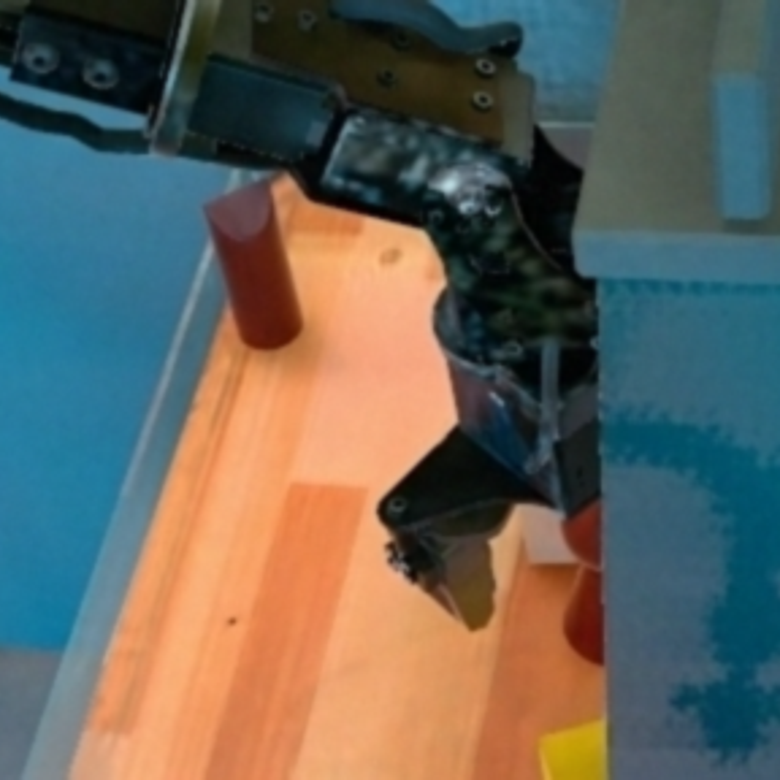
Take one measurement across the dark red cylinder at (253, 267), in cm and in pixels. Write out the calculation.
Actual span ≈ 2.7 cm
Edges: (222, 275), (289, 259)
Apparent span = √((289 − 222)² + (275 − 259)²) = 69 px
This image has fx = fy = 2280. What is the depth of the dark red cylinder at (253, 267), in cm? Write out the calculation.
Depth = focal length × actual span / apparent span = 2280 × 2.7 / 69 = 89.2 cm
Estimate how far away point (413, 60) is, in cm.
55.7
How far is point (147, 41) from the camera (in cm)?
54.6
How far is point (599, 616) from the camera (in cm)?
76.2
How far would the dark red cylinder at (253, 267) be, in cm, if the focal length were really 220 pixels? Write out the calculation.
Depth = focal length × actual span / apparent span = 220 × 2.7 / 69 = 8.6 cm
